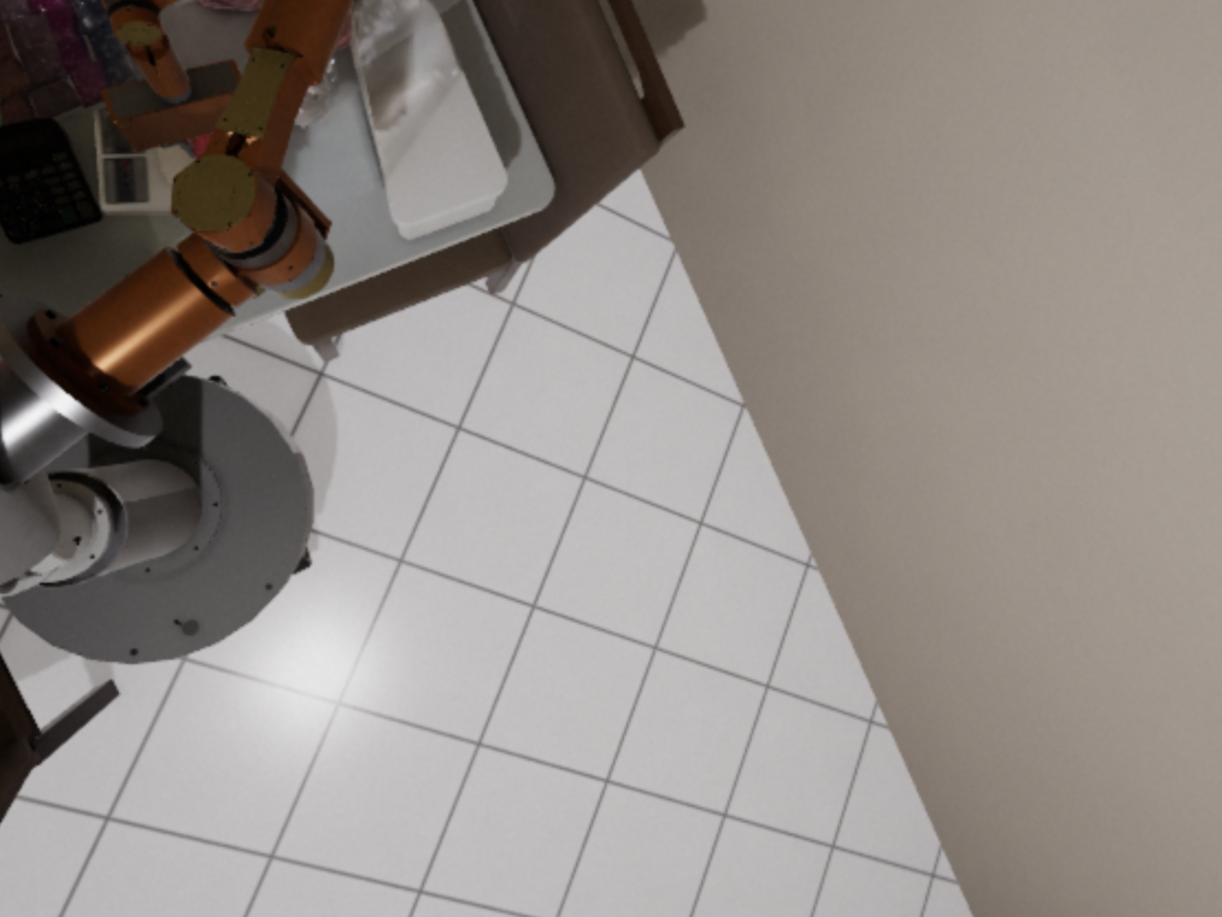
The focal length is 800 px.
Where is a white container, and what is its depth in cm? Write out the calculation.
Location: (392, 36)
Edge pixels: (367, 111), (470, 89)
Apparent size = sqrt((470 - 367)^2 + (111 - 89)^2) = 105 px
Physical size ≈ 15.2 cm
Distance from the camera = focal length * physical size / apparent size = 800 * 15.2 / 105 = 115.8 cm
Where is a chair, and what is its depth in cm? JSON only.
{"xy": [550, 80], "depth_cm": 128.0}
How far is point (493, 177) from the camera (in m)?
1.202
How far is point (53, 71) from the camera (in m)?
1.130
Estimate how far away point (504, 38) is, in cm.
134.1
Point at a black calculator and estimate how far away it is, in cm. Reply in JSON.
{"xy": [45, 190], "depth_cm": 111.3}
